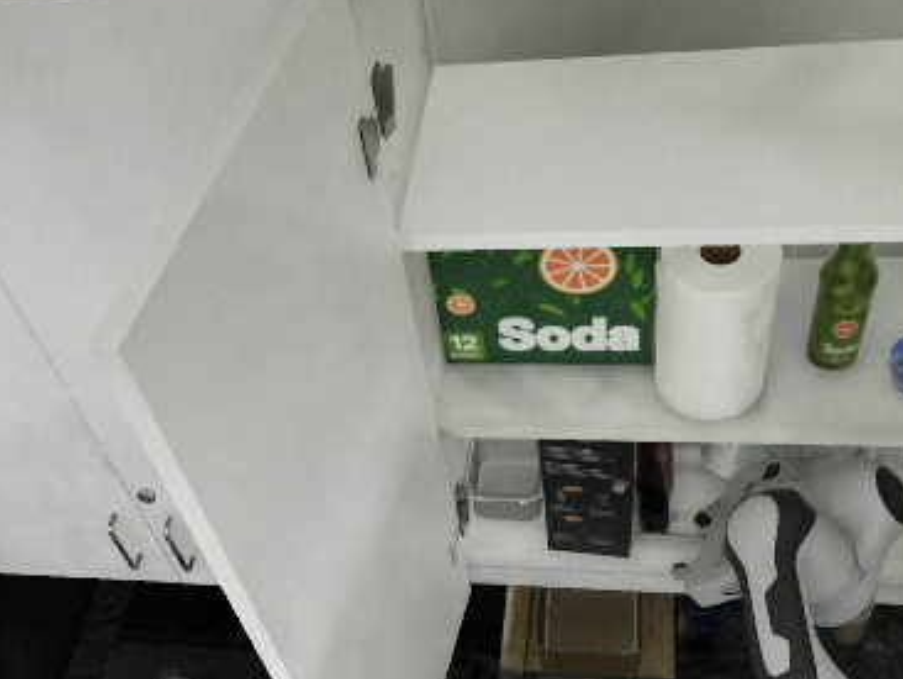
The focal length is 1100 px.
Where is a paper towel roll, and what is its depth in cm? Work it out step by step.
Position in the image: (731, 354)
Edge pixels: (656, 329), (769, 333)
Span in pixels = √((769 − 656)² + (333 − 329)²) = 113 px
Physical span ≈ 11.2 cm
Distance = focal length × physical span ÷ span in pixels = 1100 × 11.2 ÷ 113 = 109.0 cm
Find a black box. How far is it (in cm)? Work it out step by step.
Position in the image: (598, 504)
Edge pixels: (542, 498), (634, 498)
Span in pixels = 634 − 542 = 92 px
Physical span ≈ 11.1 cm
Distance = focal length × physical span ÷ span in pixels = 1100 × 11.1 ÷ 92 = 132.7 cm
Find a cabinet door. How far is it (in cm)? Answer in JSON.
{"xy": [289, 309], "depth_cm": 81.7}
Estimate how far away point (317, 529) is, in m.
0.934
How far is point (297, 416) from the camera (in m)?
0.858
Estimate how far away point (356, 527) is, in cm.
103.1
